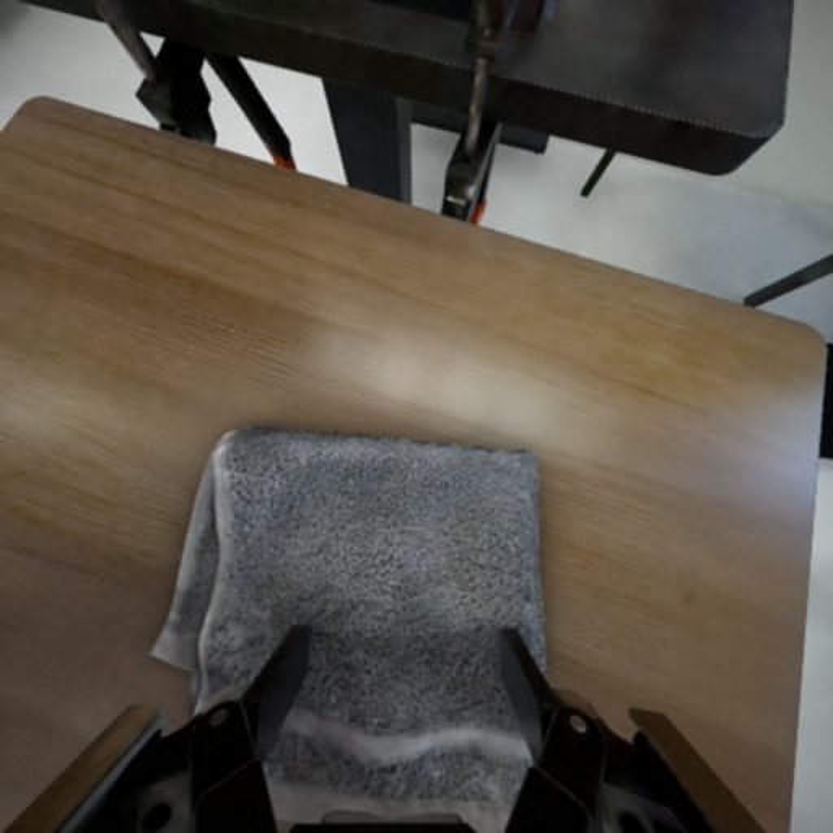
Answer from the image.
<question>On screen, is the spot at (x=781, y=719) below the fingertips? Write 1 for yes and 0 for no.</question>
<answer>1.</answer>
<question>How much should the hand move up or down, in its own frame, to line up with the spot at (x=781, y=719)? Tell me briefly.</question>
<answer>The gripper should go 5.4 centimetres down.</answer>
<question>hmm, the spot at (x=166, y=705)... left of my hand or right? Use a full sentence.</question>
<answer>To center on the spot at (x=166, y=705), the arm must translate left.</answer>
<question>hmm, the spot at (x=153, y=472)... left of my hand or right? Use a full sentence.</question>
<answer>To center on the spot at (x=153, y=472), the arm must translate left.</answer>
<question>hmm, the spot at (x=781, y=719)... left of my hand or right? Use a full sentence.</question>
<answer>To center on the spot at (x=781, y=719), the arm must translate right.</answer>
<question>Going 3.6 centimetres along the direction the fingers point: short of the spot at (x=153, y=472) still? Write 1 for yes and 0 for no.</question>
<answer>0</answer>
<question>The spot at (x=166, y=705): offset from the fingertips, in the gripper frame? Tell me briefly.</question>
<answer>It's 12.8 centimetres left, 4.6 centimetres down and 1.5 centimetres forward.</answer>
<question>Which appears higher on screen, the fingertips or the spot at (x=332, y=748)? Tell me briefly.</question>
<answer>In the 2D image, the fingertips appear higher than the spot at (x=332, y=748).</answer>
